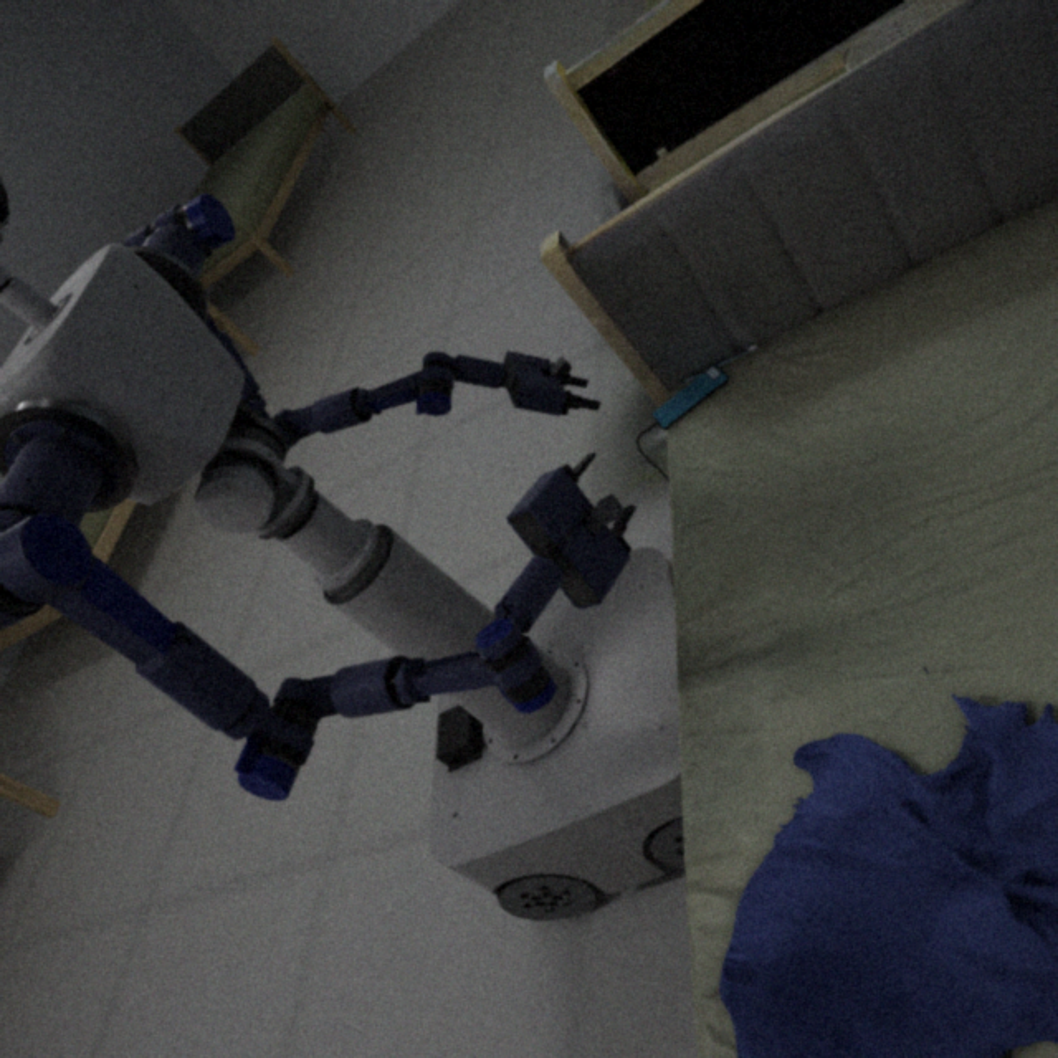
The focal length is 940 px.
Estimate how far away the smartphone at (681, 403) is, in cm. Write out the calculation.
Physical span ≈ 15.7 cm
Endpoints: (658, 422), (724, 370)
Span in pixels = sqrt((724 - 658)^2 + (422 - 370)^2) = 84 px
Depth = focal length * physical span / span in pixels = 940 * 15.7 / 84 = 175.7 cm
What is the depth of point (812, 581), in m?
1.37
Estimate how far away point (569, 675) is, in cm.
181.4
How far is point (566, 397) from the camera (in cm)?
163.8
